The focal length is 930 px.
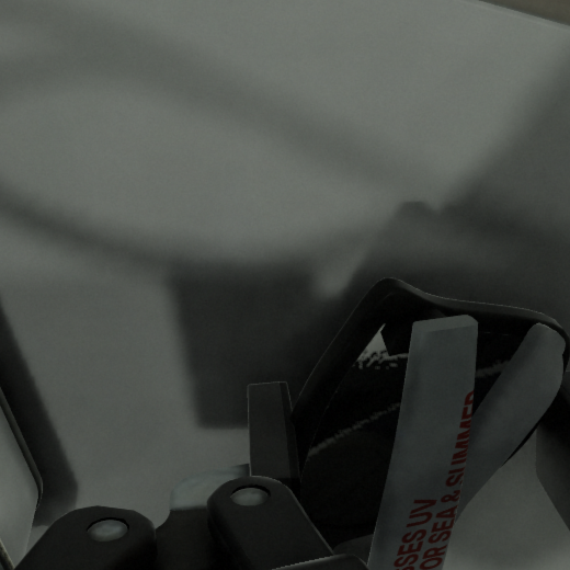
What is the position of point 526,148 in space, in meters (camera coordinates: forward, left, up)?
(0.152, -0.039, 0.022)

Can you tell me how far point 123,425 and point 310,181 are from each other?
62mm

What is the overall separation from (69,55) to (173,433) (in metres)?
0.076

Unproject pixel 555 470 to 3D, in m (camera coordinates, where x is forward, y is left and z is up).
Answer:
(0.161, -0.047, -0.032)

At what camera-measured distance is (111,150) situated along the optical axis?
0.147 metres

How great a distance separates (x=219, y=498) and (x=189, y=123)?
0.192 ft

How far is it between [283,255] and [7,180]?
47 mm

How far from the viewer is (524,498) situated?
196 millimetres

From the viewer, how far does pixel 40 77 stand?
14.0 centimetres

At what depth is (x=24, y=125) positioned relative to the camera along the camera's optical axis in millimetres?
144

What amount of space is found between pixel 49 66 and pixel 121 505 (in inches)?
3.65

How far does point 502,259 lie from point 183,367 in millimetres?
60

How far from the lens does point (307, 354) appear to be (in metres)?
0.171

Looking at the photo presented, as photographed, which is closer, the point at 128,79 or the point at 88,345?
the point at 128,79

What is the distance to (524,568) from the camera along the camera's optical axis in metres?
0.208

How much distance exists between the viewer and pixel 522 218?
0.159 metres

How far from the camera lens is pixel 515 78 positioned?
14.5 centimetres

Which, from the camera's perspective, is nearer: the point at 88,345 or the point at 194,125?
the point at 194,125

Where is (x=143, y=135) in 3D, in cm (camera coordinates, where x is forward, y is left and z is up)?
(14.6, 2.2, 2.3)

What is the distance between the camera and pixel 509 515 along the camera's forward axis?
0.650 ft
